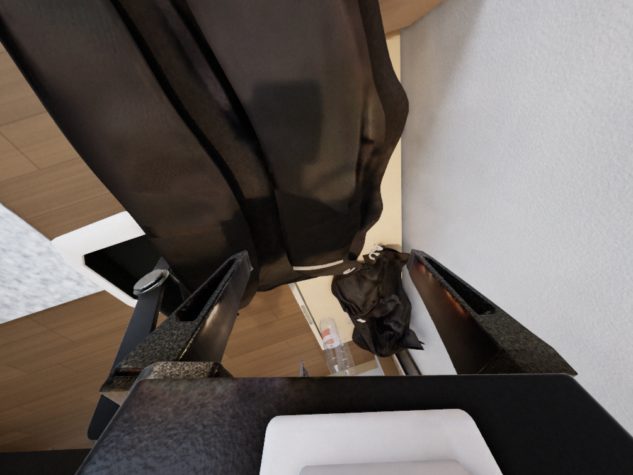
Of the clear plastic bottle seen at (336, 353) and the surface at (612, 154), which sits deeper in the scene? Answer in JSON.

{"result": "clear plastic bottle seen at (336, 353)"}

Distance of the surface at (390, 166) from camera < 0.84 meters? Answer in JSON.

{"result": true}

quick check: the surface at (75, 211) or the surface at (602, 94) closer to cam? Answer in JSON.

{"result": "surface at (602, 94)"}

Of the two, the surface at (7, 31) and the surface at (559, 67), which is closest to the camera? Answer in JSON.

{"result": "surface at (7, 31)"}

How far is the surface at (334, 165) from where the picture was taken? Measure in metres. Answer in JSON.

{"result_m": 0.153}

